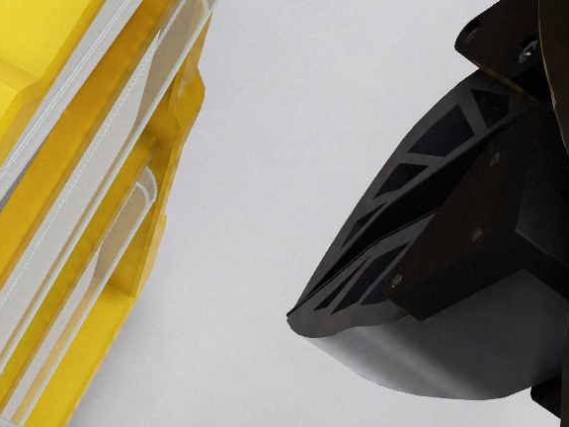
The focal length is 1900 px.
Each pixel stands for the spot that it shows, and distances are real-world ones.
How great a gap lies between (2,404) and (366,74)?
248 mm

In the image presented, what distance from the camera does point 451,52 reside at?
68.5 cm

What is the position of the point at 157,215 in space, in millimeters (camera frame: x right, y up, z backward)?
(-36, -1, -544)

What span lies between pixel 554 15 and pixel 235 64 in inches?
15.79

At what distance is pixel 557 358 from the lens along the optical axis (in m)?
0.304

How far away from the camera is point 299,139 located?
0.656 metres

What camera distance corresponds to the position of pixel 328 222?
64.3 cm

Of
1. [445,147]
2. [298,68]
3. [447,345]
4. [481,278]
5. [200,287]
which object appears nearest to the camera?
[481,278]

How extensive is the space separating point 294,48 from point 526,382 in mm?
373

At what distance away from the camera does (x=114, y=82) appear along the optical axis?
40.2 centimetres

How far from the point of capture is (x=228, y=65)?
665 millimetres

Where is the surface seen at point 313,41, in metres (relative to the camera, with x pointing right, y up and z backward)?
(0.010, 0.061, -0.676)

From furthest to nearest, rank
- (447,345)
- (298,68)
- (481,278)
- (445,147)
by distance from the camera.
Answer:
(298,68) > (445,147) > (447,345) > (481,278)

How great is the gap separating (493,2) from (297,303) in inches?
14.04

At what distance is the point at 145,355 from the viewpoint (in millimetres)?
608

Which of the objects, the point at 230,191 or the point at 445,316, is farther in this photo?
the point at 230,191

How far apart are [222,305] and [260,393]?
0.107 feet

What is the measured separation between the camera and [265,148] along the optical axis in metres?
0.652

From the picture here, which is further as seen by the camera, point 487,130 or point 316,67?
point 316,67

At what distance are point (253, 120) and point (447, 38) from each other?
82 millimetres

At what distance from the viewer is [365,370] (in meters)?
0.341

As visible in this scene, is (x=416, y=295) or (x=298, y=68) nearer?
(x=416, y=295)

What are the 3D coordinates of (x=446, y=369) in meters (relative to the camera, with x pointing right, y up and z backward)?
(0.027, -0.026, -0.317)
